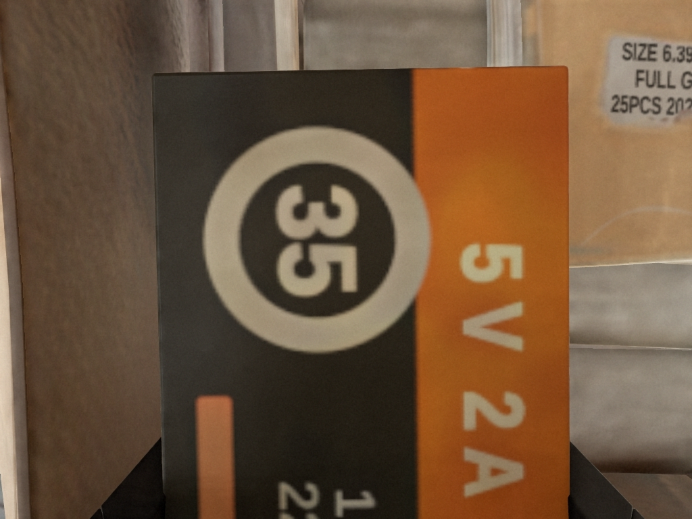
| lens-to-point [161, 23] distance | 174 millimetres |
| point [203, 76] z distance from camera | 90 millimetres |
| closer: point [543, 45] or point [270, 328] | point [270, 328] |
